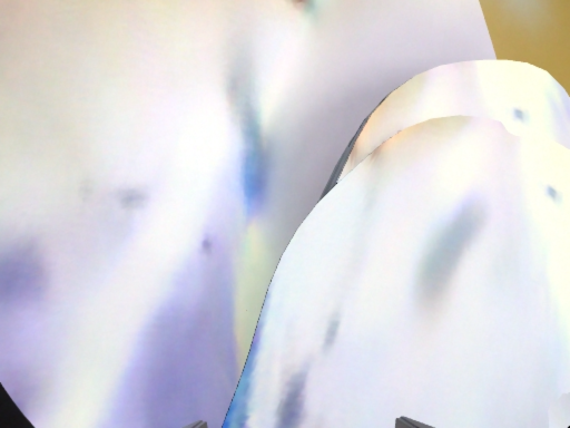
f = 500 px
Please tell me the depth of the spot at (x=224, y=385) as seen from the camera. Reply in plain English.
9.5 inches or so.
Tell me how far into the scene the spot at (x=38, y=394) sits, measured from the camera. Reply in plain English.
I'd estimate 8.1 inches.
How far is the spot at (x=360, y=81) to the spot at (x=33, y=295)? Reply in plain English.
Estimated: 8.8 inches.
